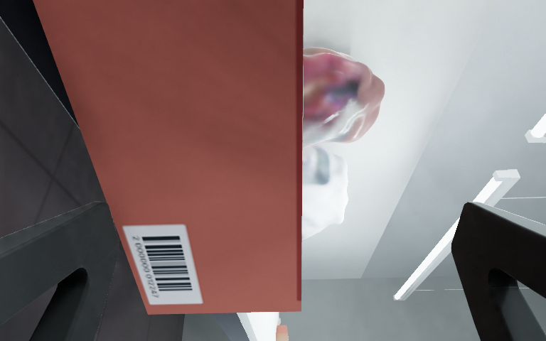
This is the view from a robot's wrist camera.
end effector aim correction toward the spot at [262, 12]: Left by 0.5 centimetres, up by 4.4 centimetres.
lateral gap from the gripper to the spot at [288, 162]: Right by 0.1 centimetres.
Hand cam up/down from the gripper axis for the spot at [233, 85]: Up.
